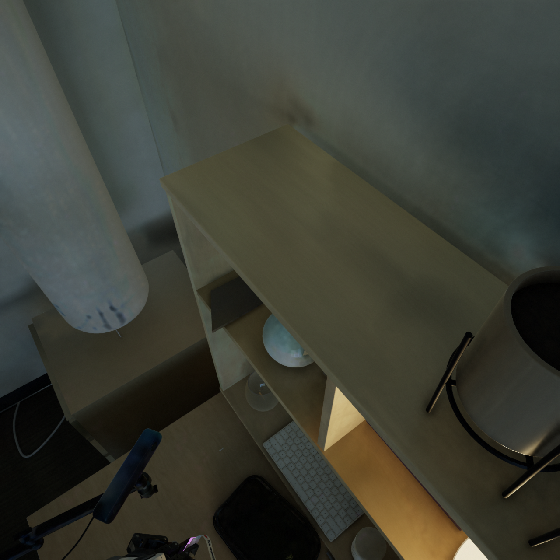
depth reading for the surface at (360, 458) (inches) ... 27
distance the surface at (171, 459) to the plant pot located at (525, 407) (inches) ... 41
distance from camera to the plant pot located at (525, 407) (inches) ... 12
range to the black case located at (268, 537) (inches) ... 40
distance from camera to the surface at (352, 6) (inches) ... 23
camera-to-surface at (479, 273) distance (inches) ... 22
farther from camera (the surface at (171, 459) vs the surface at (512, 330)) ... surface at (171, 459)
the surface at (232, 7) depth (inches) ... 31
